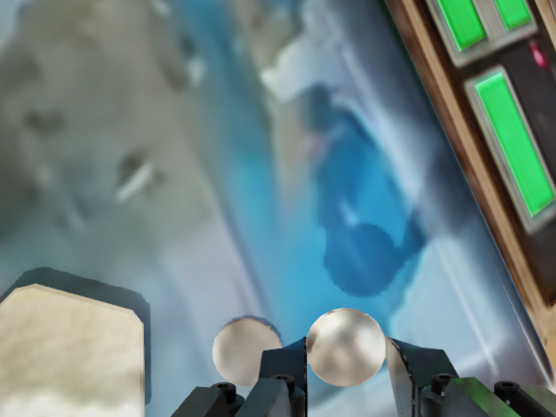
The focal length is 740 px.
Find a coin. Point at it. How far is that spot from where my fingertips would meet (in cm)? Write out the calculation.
Where the fingertips would meet: pixel (345, 344), depth ~ 23.1 cm
Coin: pixel (352, 360), depth ~ 22.8 cm
Ahead = object depth - fingertip depth = 22.8 - 23.1 = -0.3 cm
Right of the fingertips ~ 0.2 cm
Down from the fingertips ~ 0.5 cm
Total distance = sqrt(ahead**2 + right**2 + down**2) = sqrt((-0.3)**2 + 0.2**2 + 0.5**2) = 0.6 cm
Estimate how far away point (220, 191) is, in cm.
25.8
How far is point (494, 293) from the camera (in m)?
0.249
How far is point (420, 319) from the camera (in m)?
0.259
